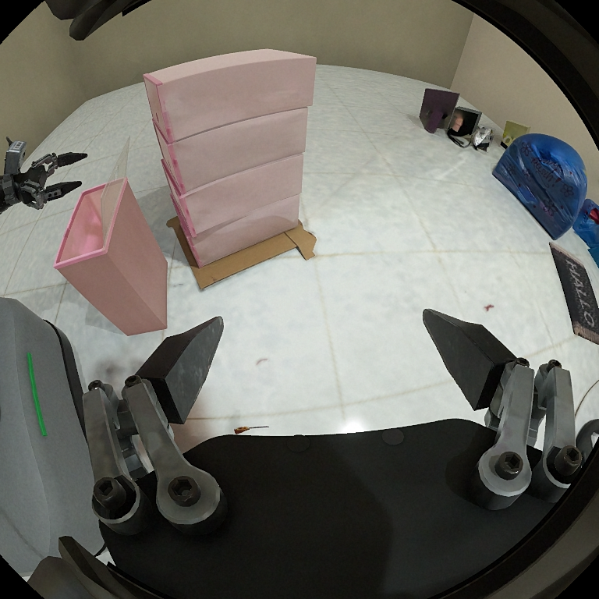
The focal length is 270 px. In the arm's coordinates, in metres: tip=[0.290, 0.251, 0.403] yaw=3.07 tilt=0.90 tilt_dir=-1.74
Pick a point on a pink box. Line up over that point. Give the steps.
Pink box: at (215, 150)
Spot straight below the gripper: (292, 407)
Error right in the picture ~ -0.157 m
Error up in the picture ~ 0.397 m
Picture right, in the arm's axes = (cos(yaw), sin(yaw)) = (cos(3.07), sin(3.07)) = (-0.997, 0.072)
Picture up, in the arm's axes = (-sin(yaw), cos(yaw)) = (-0.072, -0.997)
Move = error right * picture right + error up * picture up = -0.157 * (-0.997, 0.072) + 0.397 * (-0.072, -0.997) = (0.128, -0.407) m
New position = tip + move = (0.290, 0.251) + (0.128, -0.407) = (0.418, -0.156) m
Length of the move = sqrt(0.128**2 + (-0.407)**2) = 0.427 m
Lined up to begin with (within 0.02 m)? 0.427 >= 0.02, so no
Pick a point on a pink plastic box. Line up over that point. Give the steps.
Pink plastic box: at (125, 259)
Spot straight below the gripper: (292, 407)
Error right in the picture ~ -0.308 m
Error up in the picture ~ 0.204 m
Picture right, in the arm's axes = (cos(yaw), sin(yaw)) = (cos(3.07), sin(3.07)) = (-0.997, 0.072)
Picture up, in the arm's axes = (-sin(yaw), cos(yaw)) = (-0.072, -0.997)
Move = error right * picture right + error up * picture up = -0.308 * (-0.997, 0.072) + 0.204 * (-0.072, -0.997) = (0.292, -0.226) m
New position = tip + move = (0.290, 0.251) + (0.292, -0.226) = (0.582, 0.025) m
Length of the move = sqrt(0.292**2 + (-0.226)**2) = 0.369 m
Lined up to begin with (within 0.02 m)? 0.369 >= 0.02, so no
